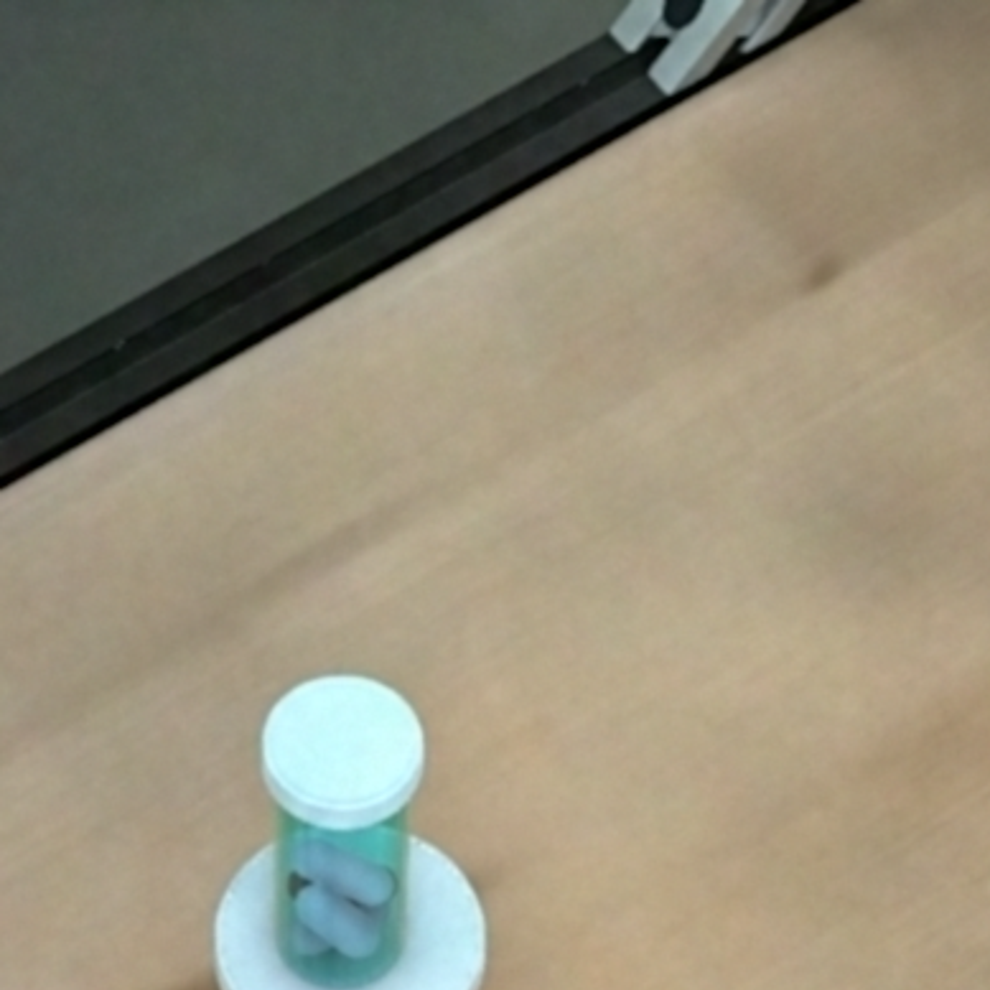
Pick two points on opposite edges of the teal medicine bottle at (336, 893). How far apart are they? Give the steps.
Real size ~ 2.2 cm
Edge pixels: (274, 893), (406, 893)
Size in the image = 406 - 274 = 132 px
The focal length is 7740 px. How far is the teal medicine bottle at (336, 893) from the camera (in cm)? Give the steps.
Depth = focal length * real size / size in the image = 7740 * 2.2 / 132 = 129.0 cm
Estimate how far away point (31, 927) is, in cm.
138.9
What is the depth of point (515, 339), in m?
1.470
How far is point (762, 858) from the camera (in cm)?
141.4
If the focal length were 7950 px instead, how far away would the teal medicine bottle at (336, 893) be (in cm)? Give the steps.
Depth = focal length * real size / size in the image = 7950 * 2.2 / 132 = 132.5 cm
